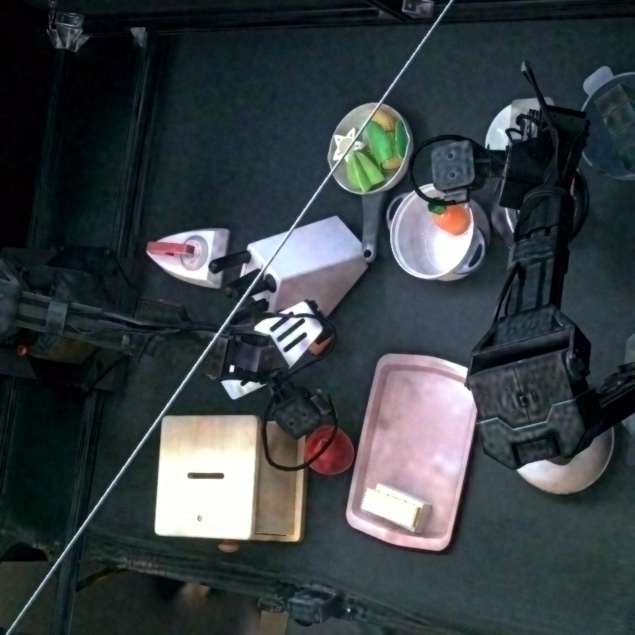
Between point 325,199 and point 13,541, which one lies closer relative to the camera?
point 325,199

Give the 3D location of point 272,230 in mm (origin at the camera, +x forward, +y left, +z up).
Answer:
(2082, 59, 115)

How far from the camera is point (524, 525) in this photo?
1.810 metres

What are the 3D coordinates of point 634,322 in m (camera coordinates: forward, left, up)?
(1.769, -0.354, -0.006)

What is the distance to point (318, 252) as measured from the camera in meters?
1.939

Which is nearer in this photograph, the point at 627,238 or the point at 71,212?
the point at 627,238

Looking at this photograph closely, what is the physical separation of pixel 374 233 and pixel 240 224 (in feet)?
0.801

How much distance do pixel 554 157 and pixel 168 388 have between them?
2.819ft

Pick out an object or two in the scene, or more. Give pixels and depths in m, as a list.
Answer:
- yellow block [398,510]: 1.866 m
- wooden toy coin box [236,500]: 1.911 m

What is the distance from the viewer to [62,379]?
86.95 inches

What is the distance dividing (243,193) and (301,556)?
49.1 cm

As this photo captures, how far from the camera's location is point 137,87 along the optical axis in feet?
7.344

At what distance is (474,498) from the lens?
6.079ft

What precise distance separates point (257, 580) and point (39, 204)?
0.668m

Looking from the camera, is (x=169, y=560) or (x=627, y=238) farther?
(x=169, y=560)

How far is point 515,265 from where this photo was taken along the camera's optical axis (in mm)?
1379

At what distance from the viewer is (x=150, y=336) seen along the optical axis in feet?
5.773

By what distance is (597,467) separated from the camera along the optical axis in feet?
5.708
